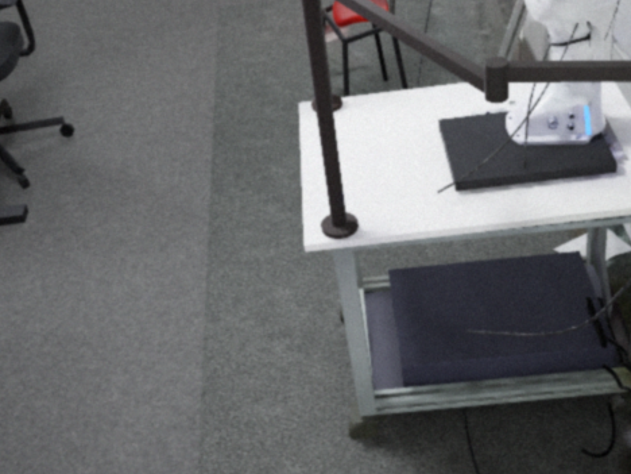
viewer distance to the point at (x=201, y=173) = 12ft
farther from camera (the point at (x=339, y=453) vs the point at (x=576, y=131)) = the point at (x=339, y=453)
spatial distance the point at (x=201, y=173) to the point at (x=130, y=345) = 3ft
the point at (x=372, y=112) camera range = 8ft
